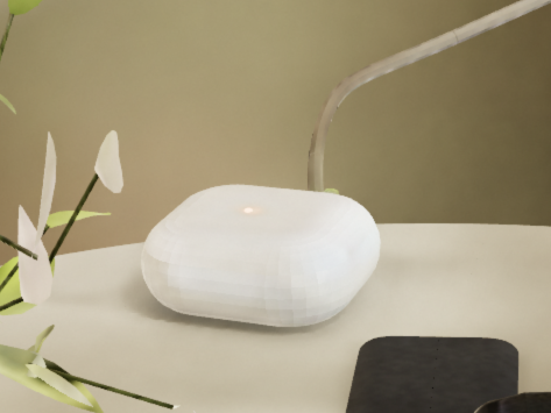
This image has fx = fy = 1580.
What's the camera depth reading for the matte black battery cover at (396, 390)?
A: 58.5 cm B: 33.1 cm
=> B: 33.1 cm
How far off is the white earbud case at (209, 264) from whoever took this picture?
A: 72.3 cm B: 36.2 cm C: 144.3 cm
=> B: 36.2 cm
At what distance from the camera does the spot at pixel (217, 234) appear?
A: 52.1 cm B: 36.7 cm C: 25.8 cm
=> B: 36.7 cm
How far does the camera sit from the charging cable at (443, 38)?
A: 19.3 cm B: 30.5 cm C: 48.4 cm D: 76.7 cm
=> C: 48.4 cm
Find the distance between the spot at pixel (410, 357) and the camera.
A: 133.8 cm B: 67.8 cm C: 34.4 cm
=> C: 34.4 cm
